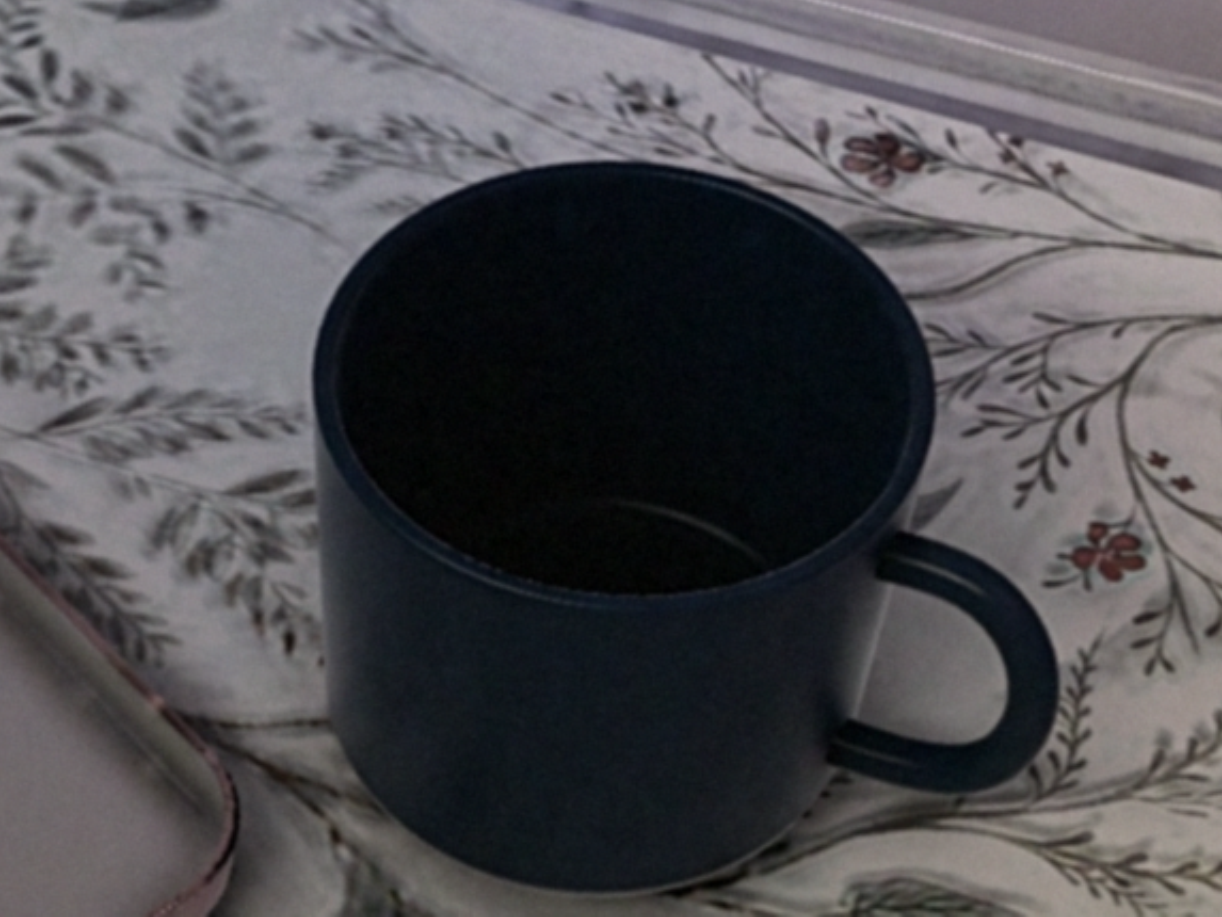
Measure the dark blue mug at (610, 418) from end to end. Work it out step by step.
Physical size ≈ 11.9 cm
Opposite edges: (533, 166), (746, 859)
Size in the image = √((746 - 533)² + (859 - 166)²) = 725 px
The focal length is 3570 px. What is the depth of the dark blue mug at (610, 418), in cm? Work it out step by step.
Distance = focal length × physical size / size in the image = 3570 × 11.9 / 725 = 58.6 cm
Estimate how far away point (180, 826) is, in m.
0.588
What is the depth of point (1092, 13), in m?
0.754
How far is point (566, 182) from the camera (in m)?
0.591
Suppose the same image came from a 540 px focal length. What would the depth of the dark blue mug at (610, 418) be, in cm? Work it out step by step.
Distance = focal length × physical size / size in the image = 540 × 11.9 / 725 = 8.9 cm
